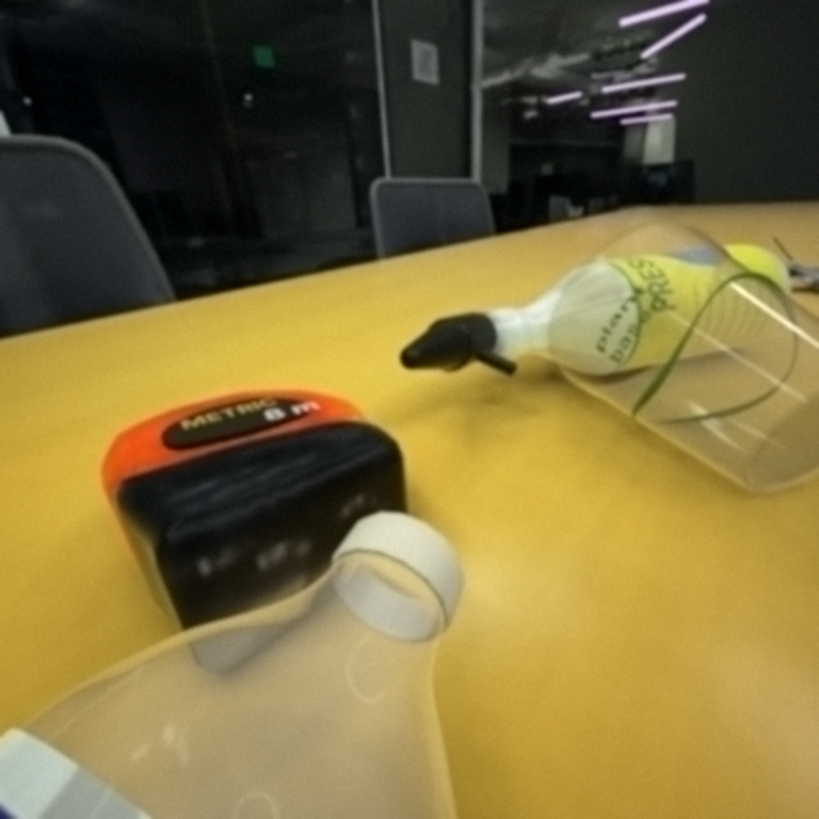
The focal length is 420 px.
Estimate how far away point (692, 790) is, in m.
0.079
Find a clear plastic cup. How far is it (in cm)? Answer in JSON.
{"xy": [729, 360], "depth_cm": 13.7}
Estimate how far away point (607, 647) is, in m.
0.105
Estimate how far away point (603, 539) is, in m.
0.137
